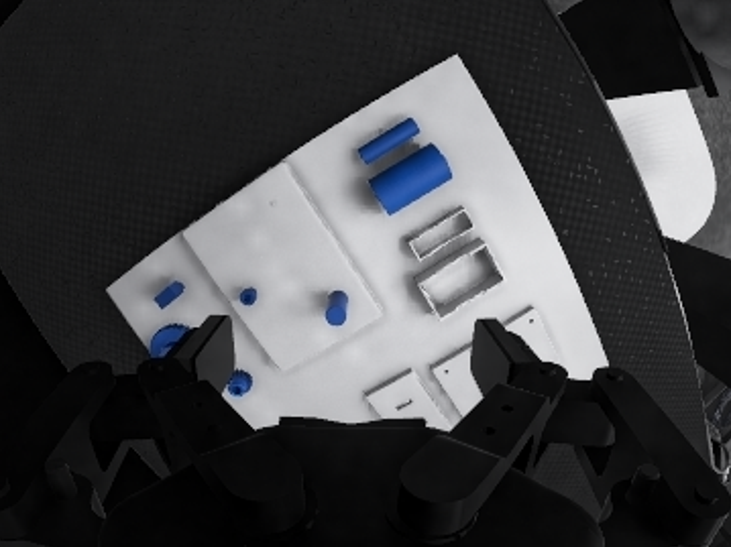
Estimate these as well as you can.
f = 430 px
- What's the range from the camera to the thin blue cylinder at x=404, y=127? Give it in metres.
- 0.316 m.
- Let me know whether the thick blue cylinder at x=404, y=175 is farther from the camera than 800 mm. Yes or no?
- No.
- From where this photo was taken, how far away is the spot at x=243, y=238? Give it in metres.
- 0.339 m.
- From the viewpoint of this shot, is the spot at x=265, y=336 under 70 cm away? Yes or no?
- Yes.
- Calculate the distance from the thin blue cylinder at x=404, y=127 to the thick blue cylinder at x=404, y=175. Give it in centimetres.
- 4.1 cm.
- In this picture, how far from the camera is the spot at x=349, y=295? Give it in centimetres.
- 35.5 cm.
